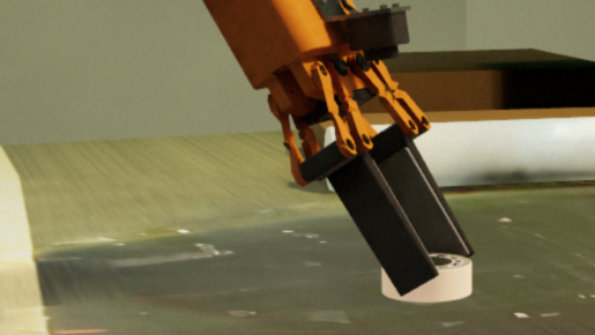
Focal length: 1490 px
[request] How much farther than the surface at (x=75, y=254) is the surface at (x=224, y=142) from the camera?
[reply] Roughly 28.3 in.
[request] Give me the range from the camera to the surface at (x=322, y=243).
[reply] Roughly 48.7 in.
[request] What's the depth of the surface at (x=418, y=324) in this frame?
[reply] Roughly 37.8 in.
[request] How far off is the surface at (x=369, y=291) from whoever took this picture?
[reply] Roughly 41.5 in.
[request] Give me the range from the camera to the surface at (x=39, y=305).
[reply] Roughly 40.8 in.
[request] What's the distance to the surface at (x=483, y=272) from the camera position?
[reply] Roughly 43.8 in.
